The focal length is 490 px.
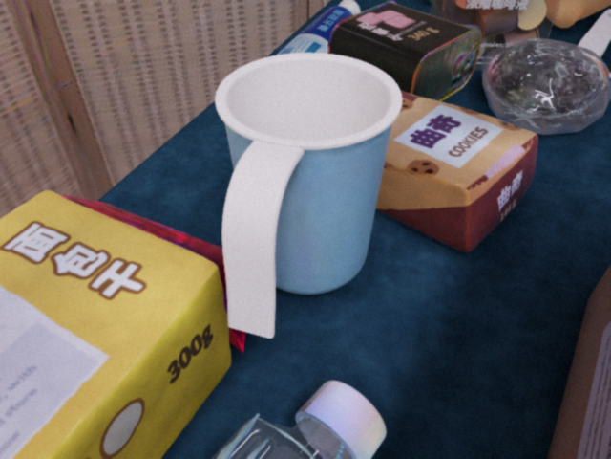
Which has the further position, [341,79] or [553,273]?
[553,273]

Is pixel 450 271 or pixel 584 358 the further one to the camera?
pixel 450 271

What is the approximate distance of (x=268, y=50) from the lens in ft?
3.340

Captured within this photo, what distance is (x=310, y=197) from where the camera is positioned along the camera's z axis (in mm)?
205

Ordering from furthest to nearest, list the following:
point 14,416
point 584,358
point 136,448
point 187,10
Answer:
point 187,10 → point 584,358 → point 136,448 → point 14,416

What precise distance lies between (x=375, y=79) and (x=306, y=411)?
0.145m

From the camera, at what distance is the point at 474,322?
0.816 ft

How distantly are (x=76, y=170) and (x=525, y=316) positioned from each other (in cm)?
99.2

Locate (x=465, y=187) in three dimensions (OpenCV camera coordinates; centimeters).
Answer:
(8.3, -2.2, 25.6)

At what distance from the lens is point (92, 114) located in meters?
0.984

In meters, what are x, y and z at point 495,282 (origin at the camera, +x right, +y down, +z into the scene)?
(0.103, 0.029, 0.268)

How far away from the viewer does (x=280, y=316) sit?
0.825 ft

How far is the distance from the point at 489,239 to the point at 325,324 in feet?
0.380

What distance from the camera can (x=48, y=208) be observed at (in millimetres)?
219

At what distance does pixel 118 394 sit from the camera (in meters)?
0.164

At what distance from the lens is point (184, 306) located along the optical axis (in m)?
0.185

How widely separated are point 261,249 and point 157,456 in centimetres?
9.8

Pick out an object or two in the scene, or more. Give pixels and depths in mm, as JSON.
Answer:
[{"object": "light blue cup", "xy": [305, 240], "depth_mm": 224}, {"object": "clear round package", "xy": [570, 89], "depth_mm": 345}]
